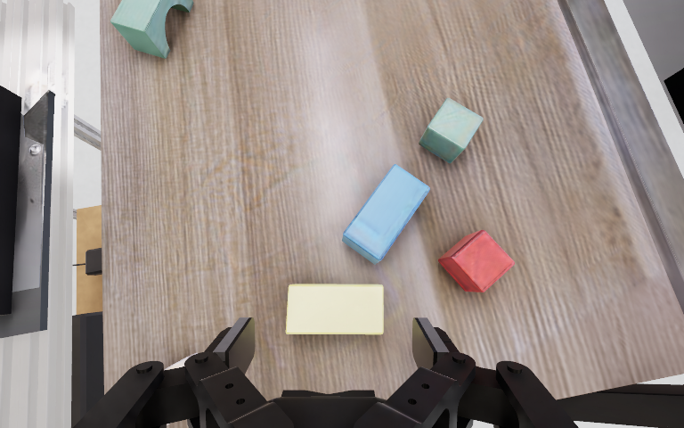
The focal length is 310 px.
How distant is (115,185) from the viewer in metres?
0.24

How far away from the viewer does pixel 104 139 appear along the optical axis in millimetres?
248

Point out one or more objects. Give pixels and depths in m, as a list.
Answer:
- blue rectangular block (378, 236): 0.200 m
- green cube (448, 135): 0.217 m
- red cube (484, 267): 0.196 m
- yellow rectangular block (320, 303): 0.192 m

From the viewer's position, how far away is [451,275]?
0.22 meters

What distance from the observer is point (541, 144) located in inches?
9.75

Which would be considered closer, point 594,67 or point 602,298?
point 602,298

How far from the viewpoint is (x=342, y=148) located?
0.25m

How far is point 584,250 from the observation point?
22.9 centimetres

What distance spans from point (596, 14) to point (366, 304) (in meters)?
0.31

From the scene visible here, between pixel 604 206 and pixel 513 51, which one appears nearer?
pixel 604 206

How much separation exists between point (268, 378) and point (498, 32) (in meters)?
0.33

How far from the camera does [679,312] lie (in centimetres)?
22.0

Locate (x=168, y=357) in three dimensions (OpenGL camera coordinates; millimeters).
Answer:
(-119, -98, -213)

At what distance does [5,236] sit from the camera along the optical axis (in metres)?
0.22

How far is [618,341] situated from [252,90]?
1.084ft

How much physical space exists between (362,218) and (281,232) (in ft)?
0.22

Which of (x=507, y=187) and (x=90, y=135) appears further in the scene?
(x=90, y=135)

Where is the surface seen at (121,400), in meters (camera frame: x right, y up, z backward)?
(-0.069, -0.059, -0.097)
